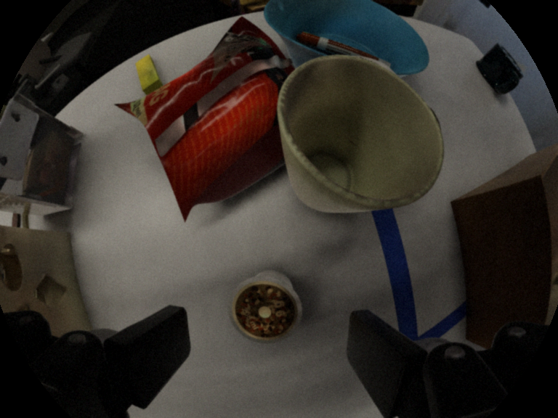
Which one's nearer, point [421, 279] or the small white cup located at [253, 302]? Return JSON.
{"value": "small white cup located at [253, 302]"}
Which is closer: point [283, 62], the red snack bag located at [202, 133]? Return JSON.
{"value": "red snack bag located at [202, 133]"}
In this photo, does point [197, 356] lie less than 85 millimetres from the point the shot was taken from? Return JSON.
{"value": false}
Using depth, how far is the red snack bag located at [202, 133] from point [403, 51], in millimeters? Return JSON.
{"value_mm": 246}
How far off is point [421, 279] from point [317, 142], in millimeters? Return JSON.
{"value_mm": 170}
